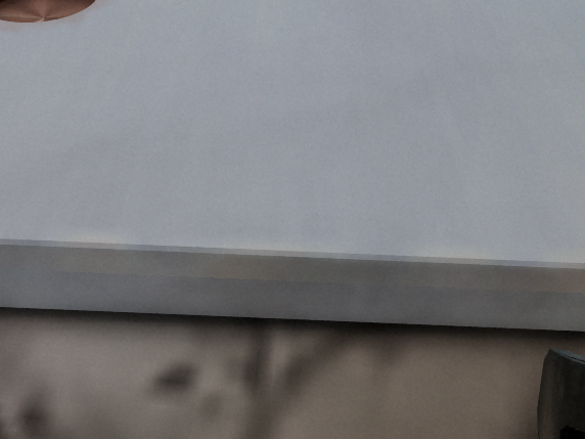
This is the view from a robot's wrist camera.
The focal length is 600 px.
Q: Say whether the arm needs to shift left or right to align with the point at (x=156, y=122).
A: Left
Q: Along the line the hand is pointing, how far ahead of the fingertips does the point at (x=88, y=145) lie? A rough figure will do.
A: 3 centimeters
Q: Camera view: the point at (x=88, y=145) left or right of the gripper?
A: Left
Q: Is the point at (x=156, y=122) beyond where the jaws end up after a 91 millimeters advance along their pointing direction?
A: No
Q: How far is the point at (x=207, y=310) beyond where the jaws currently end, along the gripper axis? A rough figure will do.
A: 2 centimeters
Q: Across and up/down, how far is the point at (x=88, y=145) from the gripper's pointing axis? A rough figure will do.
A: Left 3 centimeters, then up 3 centimeters
